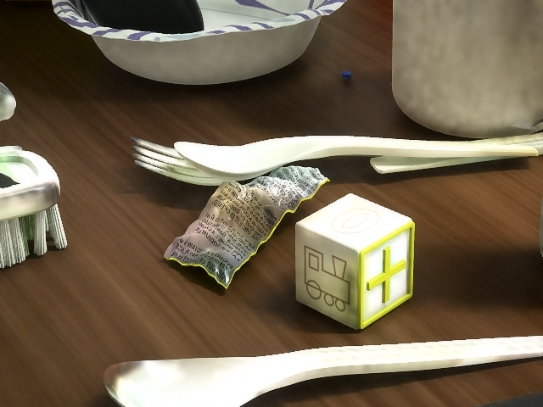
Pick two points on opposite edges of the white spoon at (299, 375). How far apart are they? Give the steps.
True span ≈ 12.1 cm
Opposite edges: (106, 389), (489, 362)
Apparent span = √((489 - 106)² + (389 - 362)²) = 384 px
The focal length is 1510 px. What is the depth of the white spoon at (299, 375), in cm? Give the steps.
Distance from the camera = focal length × true span / apparent span = 1510 × 12.1 / 384 = 47.6 cm
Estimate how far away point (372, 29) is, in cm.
75.5
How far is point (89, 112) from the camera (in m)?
0.665
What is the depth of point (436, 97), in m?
0.624
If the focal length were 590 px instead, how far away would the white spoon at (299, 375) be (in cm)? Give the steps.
Distance from the camera = focal length × true span / apparent span = 590 × 12.1 / 384 = 18.6 cm
